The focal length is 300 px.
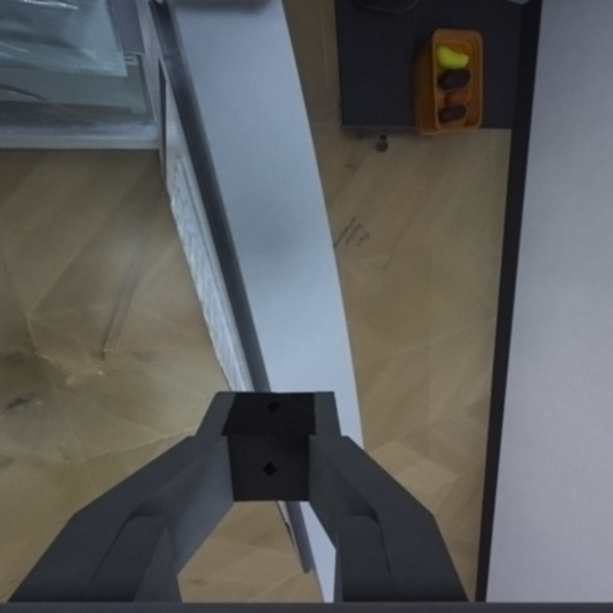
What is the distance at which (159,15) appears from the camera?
0.169 m

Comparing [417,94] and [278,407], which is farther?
[417,94]

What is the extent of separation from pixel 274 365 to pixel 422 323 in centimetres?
107.0

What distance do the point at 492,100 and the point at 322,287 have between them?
1295mm

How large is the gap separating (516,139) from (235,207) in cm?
141.0

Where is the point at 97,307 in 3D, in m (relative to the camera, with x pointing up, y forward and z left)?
(-0.003, 0.707, 0.495)

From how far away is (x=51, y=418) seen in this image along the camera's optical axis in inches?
28.16

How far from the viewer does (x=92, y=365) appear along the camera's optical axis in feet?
2.388

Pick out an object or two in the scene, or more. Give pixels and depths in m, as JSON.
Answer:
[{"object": "yellow-green curved fruit", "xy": [444, 58], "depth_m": 0.849}, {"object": "aubergine", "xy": [458, 77], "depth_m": 0.856}]

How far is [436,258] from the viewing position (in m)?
1.135

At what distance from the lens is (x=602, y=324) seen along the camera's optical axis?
3.406 ft

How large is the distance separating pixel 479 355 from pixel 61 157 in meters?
1.610

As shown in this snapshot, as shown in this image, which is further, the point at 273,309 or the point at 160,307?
the point at 160,307

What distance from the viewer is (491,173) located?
116.3 centimetres

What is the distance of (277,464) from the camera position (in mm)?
61

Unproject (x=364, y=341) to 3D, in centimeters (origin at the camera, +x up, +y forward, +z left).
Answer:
(-12.5, 107.3, -20.8)

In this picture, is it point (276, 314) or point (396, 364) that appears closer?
point (276, 314)

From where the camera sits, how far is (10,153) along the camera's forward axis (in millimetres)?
590
